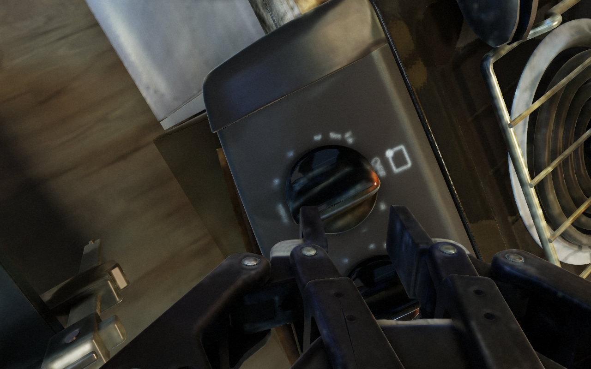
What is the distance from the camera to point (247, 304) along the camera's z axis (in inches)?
4.58

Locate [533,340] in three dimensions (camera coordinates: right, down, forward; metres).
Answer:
(0.071, 0.047, 0.120)

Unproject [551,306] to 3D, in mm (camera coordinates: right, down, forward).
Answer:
(75, 36, 117)

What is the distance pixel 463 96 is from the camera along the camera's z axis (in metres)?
0.249

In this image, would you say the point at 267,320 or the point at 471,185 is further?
the point at 471,185

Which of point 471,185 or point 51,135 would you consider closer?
point 471,185

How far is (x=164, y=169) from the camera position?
1017 mm

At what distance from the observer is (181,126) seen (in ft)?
1.629

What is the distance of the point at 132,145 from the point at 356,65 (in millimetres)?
877

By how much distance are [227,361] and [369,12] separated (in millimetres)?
187

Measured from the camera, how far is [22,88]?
880 millimetres

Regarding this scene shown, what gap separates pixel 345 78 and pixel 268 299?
0.465ft

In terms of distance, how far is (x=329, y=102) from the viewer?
0.223m

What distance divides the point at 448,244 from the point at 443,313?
0.102 ft

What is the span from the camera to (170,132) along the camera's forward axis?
579 mm

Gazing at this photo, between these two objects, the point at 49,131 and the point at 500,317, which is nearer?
the point at 500,317

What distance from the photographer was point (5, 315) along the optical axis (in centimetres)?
20.2
